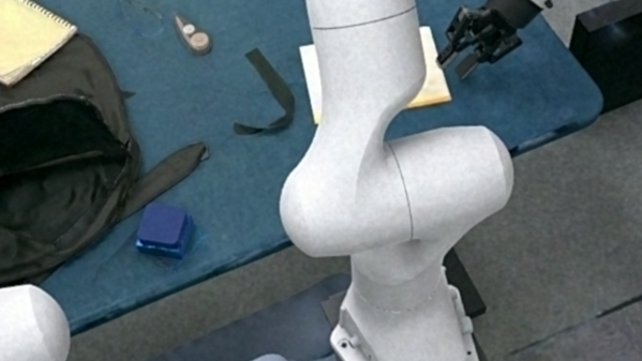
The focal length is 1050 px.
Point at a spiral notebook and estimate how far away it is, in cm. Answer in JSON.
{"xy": [14, 41], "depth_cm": 167.5}
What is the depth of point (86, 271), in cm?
148.7
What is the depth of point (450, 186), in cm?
109.8
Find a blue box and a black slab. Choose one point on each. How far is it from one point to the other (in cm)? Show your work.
Blue box: pixel (155, 225), depth ≈ 147.4 cm
Black slab: pixel (620, 47), depth ≈ 232.4 cm
Gap across the image ≈ 93.7 cm
Depth gap = 232.4 − 147.4 = 85.0 cm
Distance = √(gap across the image² + depth gap²) = √(93.7² + 85.0²) = 126.5 cm
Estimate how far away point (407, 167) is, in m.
1.10
